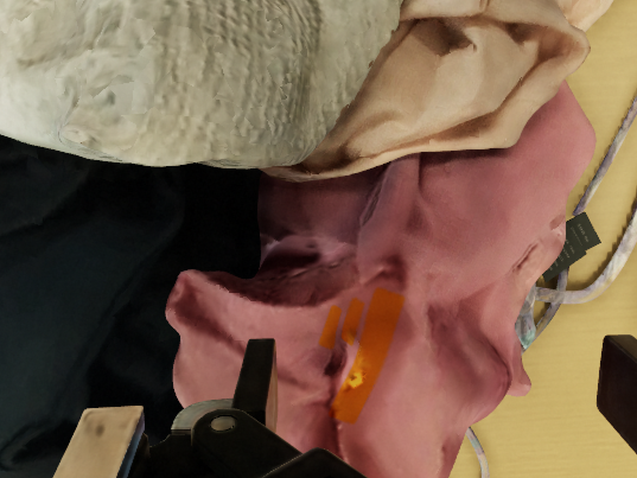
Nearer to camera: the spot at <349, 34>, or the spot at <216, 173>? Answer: spot at <349, 34>
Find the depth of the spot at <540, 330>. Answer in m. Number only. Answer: 0.32
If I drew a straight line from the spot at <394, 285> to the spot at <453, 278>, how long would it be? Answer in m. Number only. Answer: 0.03
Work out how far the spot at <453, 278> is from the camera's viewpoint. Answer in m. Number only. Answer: 0.23
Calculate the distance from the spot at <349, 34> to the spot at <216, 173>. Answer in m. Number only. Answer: 0.08
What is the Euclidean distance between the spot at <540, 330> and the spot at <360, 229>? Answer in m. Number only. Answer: 0.15
